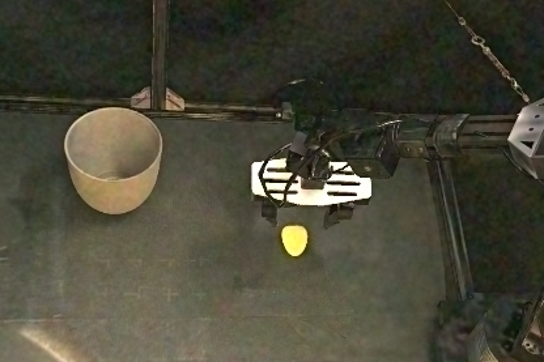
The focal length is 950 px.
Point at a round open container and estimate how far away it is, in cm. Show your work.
Pixel: (124, 156)
Opposite edges: (113, 107), (113, 213)
Size in pixels = 213 - 107 = 106 px
True size ≈ 14.3 cm
Distance from the camera = focal length * true size / size in pixels = 950 * 14.3 / 106 = 128.2 cm
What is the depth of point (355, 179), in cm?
120.1
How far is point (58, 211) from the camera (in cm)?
129.7
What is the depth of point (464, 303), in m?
1.281
